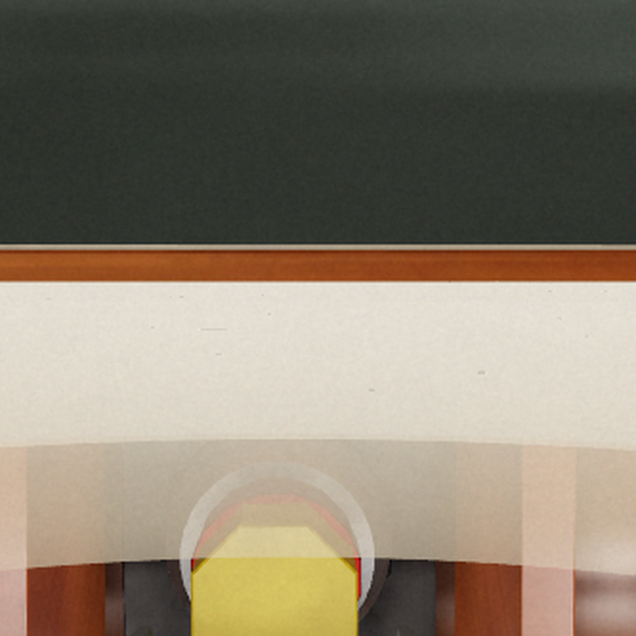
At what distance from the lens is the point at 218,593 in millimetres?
119

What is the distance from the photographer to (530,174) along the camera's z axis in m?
0.318

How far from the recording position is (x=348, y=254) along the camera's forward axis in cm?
9.2

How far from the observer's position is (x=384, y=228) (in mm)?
318

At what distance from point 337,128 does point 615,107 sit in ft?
0.295

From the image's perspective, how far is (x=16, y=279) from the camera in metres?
0.092

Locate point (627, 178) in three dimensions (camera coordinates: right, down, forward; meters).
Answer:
(0.100, -0.045, 0.319)

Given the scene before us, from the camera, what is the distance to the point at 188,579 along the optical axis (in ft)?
0.456

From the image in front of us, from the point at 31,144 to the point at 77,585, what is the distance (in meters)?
0.202

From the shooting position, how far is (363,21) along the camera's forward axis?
1.031 ft

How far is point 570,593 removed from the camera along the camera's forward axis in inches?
4.74

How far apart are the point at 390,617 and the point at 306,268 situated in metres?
0.082

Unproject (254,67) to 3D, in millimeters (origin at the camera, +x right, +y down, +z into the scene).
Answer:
(-20, -81, 314)

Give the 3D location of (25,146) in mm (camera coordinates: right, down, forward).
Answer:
(-94, -55, 314)

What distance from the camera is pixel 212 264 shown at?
9.2cm
